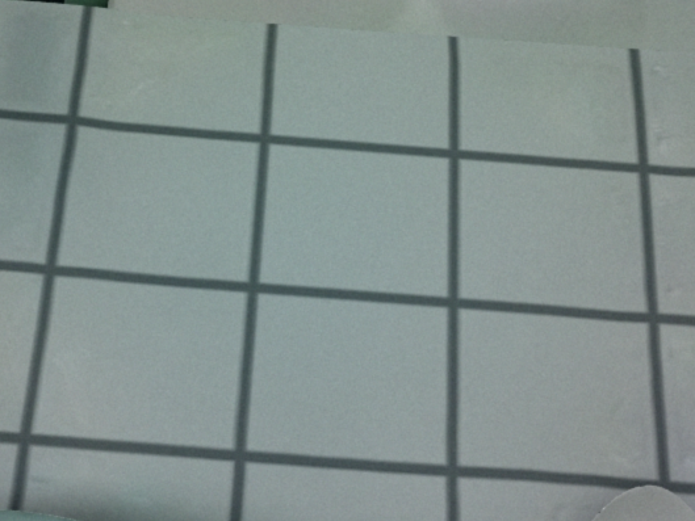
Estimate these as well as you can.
What's the depth to pixel (664, 215)? Report lengths in millimetres. Just the number. -> 295
distance from camera to pixel (15, 375)? Report lengths in millimetres. Just the number. -> 264
Pixel (382, 235) and pixel (402, 288): distance? Report lengths in millimetres. Just the number. -> 14
From pixel (652, 435), how far is pixel (664, 215)? Report lengths in millimetres. Just the number. -> 56
From the camera, how far is pixel (652, 435)? Report lengths in millimetres. Just the number. -> 273
Estimate the true distance between pixel (8, 192) and pixel (305, 175). Report lengths in millimetres. Just the number. -> 72
